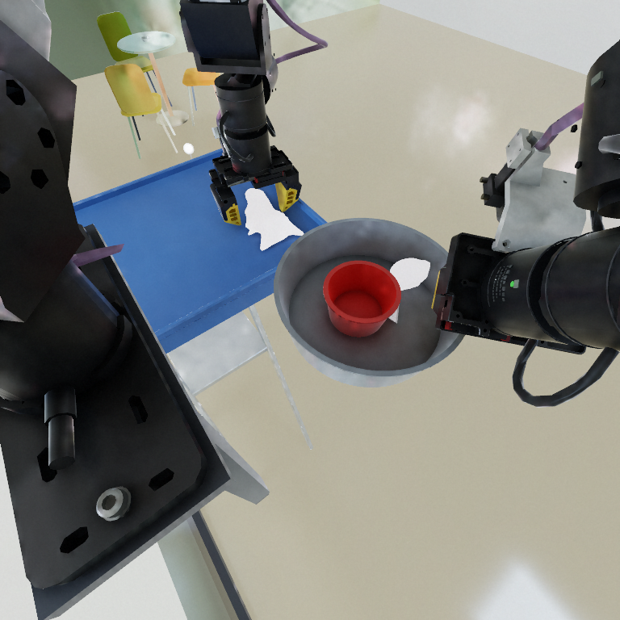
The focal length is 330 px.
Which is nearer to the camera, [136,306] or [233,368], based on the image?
[136,306]

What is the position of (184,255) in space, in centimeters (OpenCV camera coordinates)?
(-19.6, -8.5, 50.7)

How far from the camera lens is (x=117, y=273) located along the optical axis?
214 mm

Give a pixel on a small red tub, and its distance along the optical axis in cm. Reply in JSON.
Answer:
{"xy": [345, 286], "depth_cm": 33.6}

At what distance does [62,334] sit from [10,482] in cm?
6.6

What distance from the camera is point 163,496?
0.13 metres

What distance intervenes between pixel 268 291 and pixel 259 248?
7.3 centimetres

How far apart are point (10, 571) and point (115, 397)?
73.2 centimetres

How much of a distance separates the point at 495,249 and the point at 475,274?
0.066ft

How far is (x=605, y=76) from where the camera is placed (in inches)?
5.40

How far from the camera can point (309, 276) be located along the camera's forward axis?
361mm

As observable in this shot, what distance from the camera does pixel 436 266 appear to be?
0.34 m

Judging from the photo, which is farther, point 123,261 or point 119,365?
point 123,261

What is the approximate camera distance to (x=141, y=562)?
0.99m

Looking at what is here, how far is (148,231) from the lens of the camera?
1.765ft

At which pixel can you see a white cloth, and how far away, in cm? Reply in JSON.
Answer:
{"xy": [276, 232], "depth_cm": 52.7}

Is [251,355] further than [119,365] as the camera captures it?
Yes

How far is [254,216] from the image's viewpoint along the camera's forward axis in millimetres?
536

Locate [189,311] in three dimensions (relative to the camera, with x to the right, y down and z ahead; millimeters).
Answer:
(-166, 2, 448)
